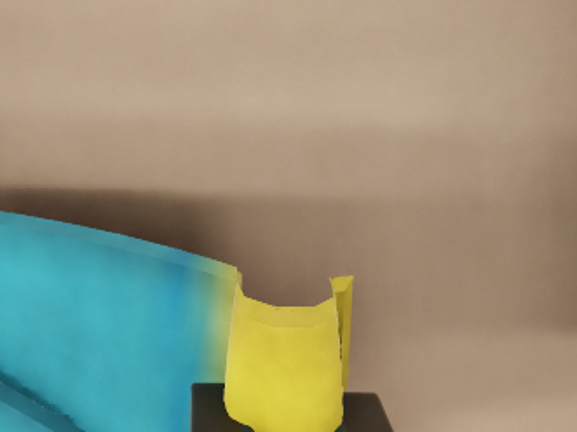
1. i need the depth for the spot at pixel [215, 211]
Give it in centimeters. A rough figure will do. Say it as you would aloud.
fourteen centimetres
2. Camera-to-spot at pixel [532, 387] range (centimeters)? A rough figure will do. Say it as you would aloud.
fifteen centimetres
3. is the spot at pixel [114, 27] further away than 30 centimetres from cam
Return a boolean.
false
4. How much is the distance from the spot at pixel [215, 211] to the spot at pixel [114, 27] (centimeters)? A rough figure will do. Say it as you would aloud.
three centimetres
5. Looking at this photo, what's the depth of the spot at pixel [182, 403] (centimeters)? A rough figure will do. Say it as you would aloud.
thirteen centimetres
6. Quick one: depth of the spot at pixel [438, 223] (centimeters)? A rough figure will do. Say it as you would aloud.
fourteen centimetres
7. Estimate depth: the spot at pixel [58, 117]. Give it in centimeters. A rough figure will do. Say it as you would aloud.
fourteen centimetres
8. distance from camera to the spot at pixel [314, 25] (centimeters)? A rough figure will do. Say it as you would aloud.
fourteen centimetres
